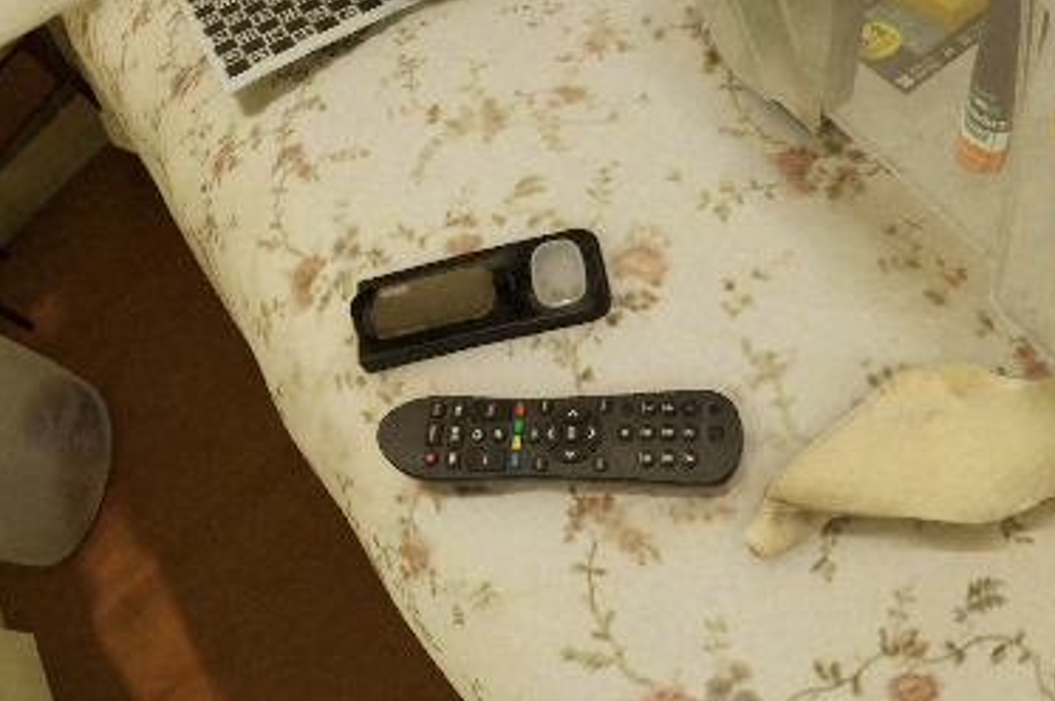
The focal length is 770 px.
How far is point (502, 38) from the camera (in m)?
0.566
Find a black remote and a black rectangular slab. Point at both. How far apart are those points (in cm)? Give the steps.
Black remote: at (612, 442), depth ≈ 37.1 cm
Black rectangular slab: at (420, 303), depth ≈ 44.3 cm
Gap across the image ≈ 12.9 cm
Depth gap = 44.3 − 37.1 = 7.2 cm
Straight-line distance = √(gap across the image² + depth gap²) = √(12.9² + 7.2²) = 14.8 cm
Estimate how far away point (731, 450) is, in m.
0.360
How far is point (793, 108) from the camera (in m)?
0.468
